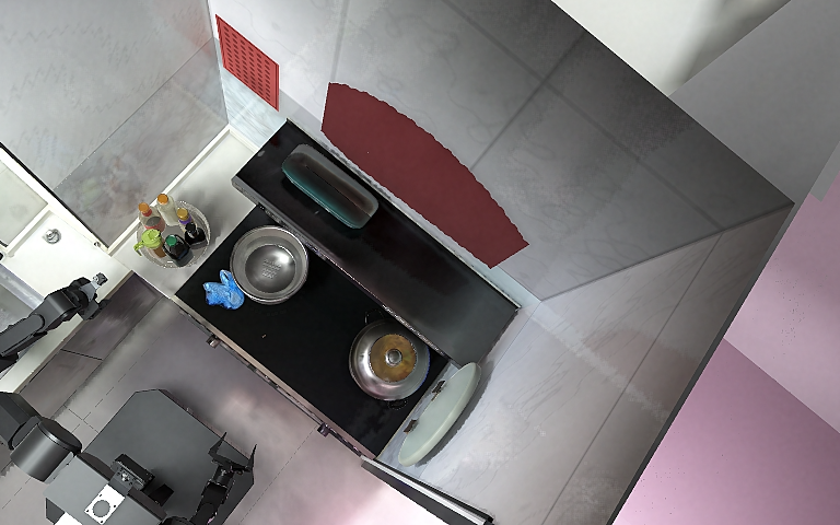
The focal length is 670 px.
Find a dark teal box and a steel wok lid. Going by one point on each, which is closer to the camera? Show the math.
Dark teal box: at (317, 174), depth ≈ 189.7 cm
Steel wok lid: at (393, 374), depth ≈ 217.1 cm
Compare the depths: 189.7 < 217.1
Answer: dark teal box
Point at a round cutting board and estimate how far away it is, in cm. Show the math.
Position in the image: (415, 442)
Edges: (403, 465), (476, 364)
Span in pixels = √((476 - 403)² + (465 - 364)²) = 125 px
True span ≈ 32.6 cm
Depth = focal length · true span / span in pixels = 670 · 32.6 / 125 = 174.7 cm
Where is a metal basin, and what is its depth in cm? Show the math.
Position in the image: (276, 278)
Edges: (241, 236), (296, 291)
Span in pixels = √((296 - 241)² + (291 - 236)²) = 78 px
True span ≈ 25.8 cm
Depth = focal length · true span / span in pixels = 670 · 25.8 / 78 = 221.6 cm
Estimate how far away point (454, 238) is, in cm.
190.3
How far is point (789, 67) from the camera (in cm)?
145.3
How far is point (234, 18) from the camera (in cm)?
165.7
